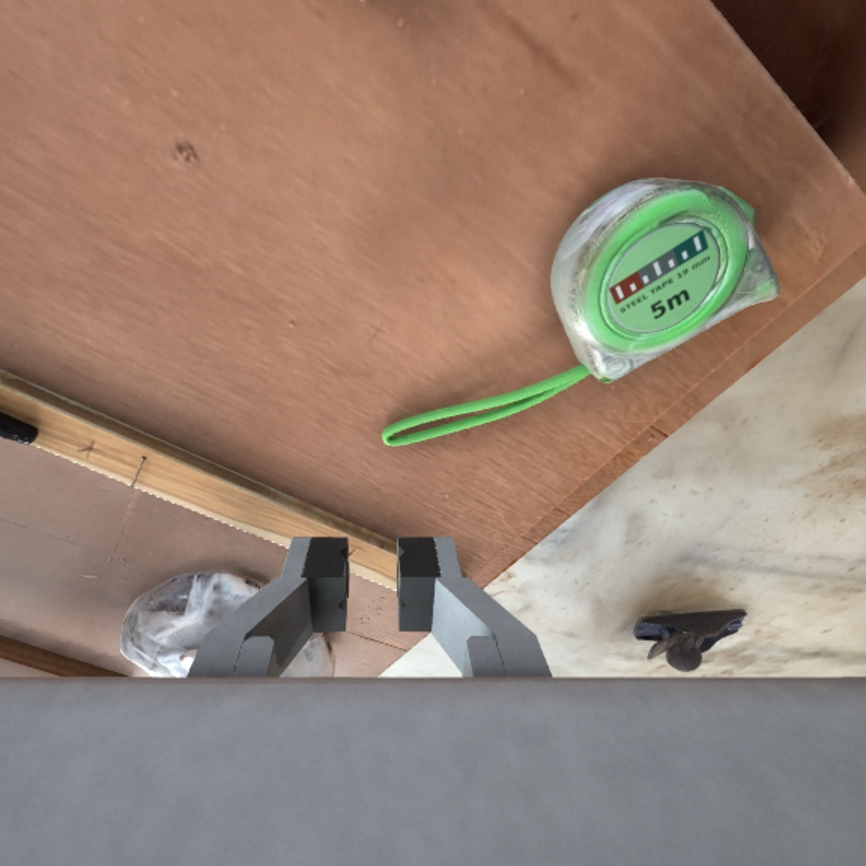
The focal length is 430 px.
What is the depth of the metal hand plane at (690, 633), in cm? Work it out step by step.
Physical size ≈ 6.7 cm
Edges: (689, 612), (693, 670)
Size in pixels = √((693 - 689)² + (670 - 612)²) = 58 px
Distance = focal length · physical size / size in pixels = 430 · 6.7 / 58 = 49.7 cm
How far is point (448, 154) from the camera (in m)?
0.16
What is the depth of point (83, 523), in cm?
31.6
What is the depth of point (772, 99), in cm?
15.2
